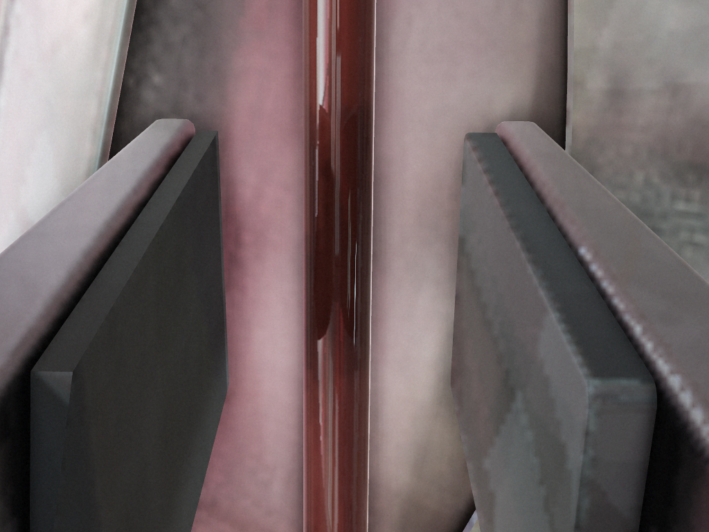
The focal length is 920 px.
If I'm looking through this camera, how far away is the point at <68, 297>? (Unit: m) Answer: 0.050m
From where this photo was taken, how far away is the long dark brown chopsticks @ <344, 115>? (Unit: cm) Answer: 9.7cm
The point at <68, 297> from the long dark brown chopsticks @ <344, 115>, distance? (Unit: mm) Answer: 52mm
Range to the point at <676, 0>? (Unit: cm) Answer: 11.0cm
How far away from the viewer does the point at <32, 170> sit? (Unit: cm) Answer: 10.0cm
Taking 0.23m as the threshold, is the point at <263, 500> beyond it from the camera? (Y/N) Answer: N
